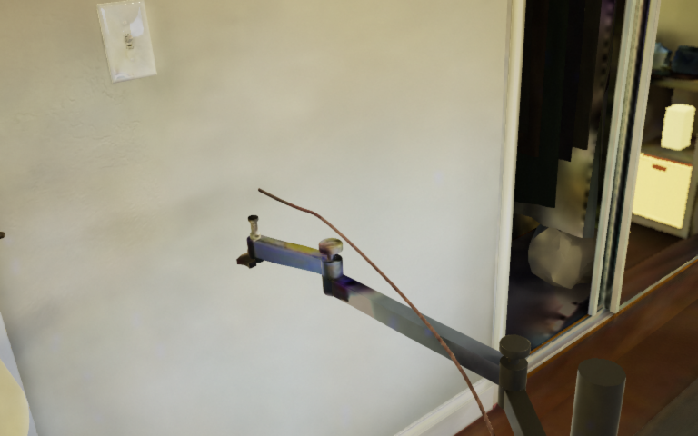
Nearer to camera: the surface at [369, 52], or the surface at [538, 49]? The surface at [369, 52]
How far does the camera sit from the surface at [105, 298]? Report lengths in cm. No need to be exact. About 122 centimetres
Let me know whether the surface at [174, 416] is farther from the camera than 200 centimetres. No
